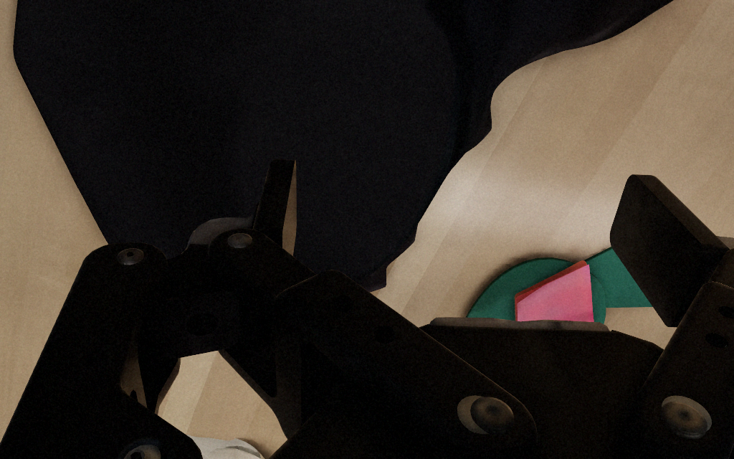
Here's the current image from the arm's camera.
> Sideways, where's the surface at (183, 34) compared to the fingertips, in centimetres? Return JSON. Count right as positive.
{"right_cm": -10.8}
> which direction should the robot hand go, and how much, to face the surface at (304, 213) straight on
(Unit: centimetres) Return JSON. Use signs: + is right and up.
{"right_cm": -5.1, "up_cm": -6.4}
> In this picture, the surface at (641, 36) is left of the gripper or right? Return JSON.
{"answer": "right"}
